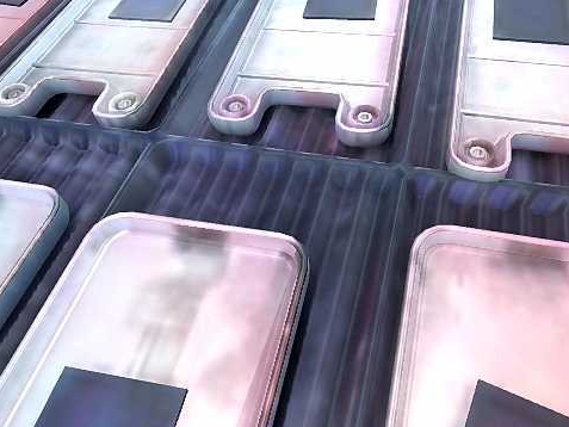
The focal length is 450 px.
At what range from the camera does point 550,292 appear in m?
0.07

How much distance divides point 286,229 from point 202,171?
2.7 centimetres

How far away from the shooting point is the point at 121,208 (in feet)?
0.32

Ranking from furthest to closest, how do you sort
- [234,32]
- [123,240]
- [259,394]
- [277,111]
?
[234,32] > [277,111] > [123,240] > [259,394]

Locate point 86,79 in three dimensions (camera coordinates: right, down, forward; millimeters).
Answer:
(-50, -34, 120)

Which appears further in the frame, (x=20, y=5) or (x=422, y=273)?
(x=20, y=5)

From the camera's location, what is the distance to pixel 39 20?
14.6cm

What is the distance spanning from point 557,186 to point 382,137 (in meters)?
0.04

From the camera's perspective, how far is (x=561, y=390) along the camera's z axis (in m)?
0.06

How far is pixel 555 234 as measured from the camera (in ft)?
0.27

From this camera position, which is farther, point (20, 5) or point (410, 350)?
point (20, 5)

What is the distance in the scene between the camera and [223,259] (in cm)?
8.6

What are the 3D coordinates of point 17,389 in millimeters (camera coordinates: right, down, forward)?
(-42, 28, 75)

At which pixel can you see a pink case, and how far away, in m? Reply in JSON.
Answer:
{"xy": [564, 17], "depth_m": 0.118}

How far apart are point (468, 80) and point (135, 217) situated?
0.273 feet

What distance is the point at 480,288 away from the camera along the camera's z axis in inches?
2.97

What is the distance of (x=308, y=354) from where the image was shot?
77 mm
